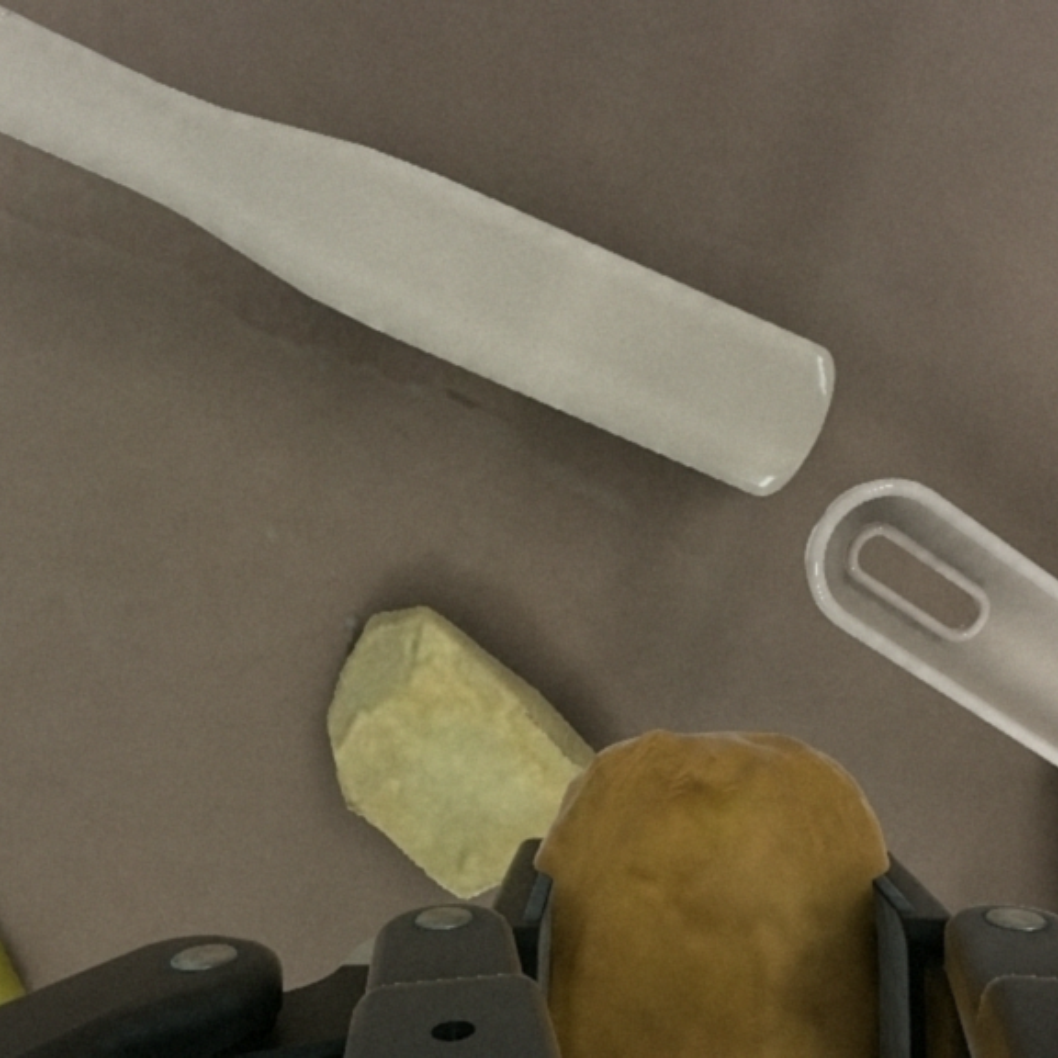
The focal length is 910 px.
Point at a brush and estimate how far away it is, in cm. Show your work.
Position in the image: (434, 267)
Endpoints: (247, 256), (303, 130)
Apparent span = sqrt((303 - 247)**2 + (256 - 130)**2) = 138 px
Real span ~ 3.0 cm
Distance from the camera = focal length * real span / apparent span = 910 * 3.0 / 138 = 19.8 cm
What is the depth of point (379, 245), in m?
0.200
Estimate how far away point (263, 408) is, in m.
0.258
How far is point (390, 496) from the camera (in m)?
0.261
